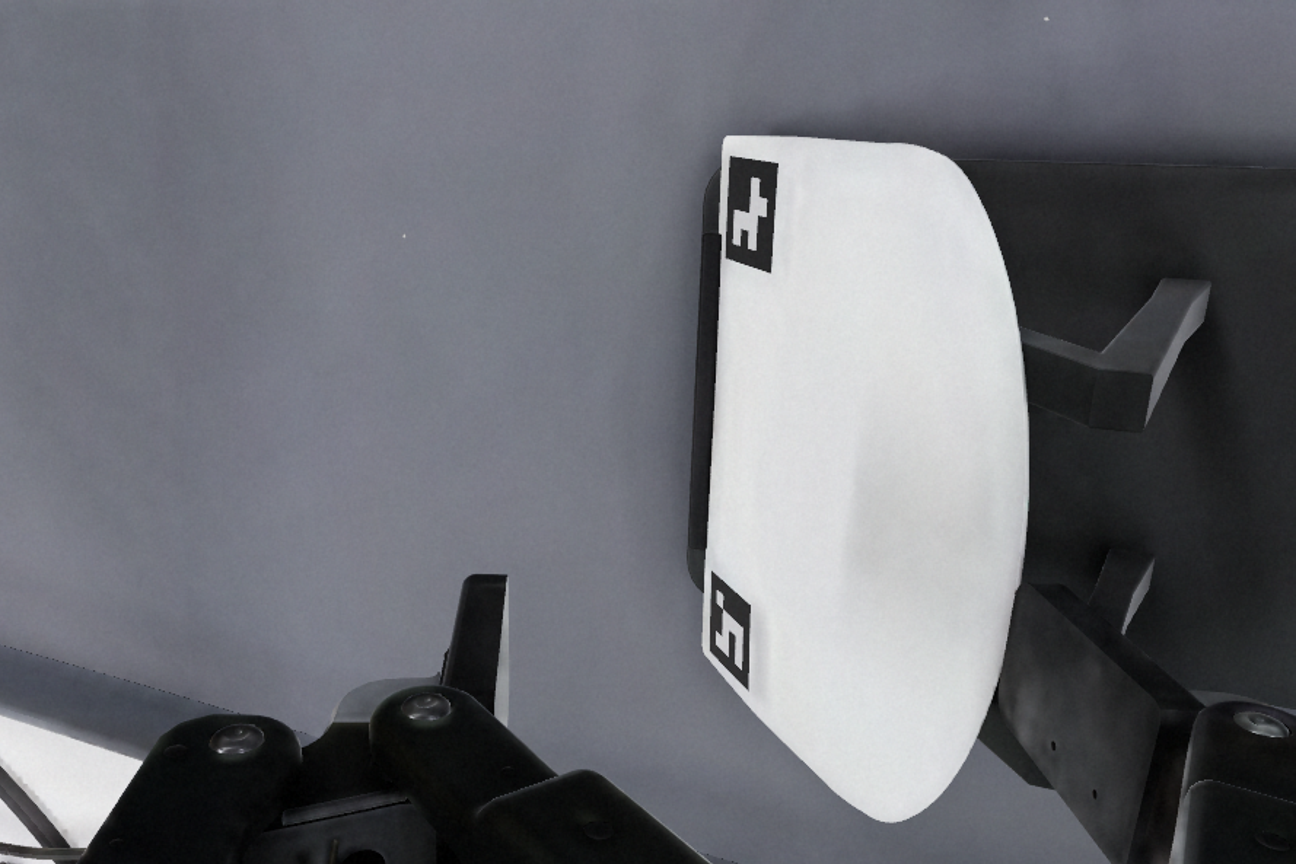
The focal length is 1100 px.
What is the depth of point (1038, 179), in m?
0.21
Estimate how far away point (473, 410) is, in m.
0.28
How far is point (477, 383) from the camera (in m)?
0.28
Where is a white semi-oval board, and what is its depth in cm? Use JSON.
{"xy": [923, 484], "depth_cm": 17.3}
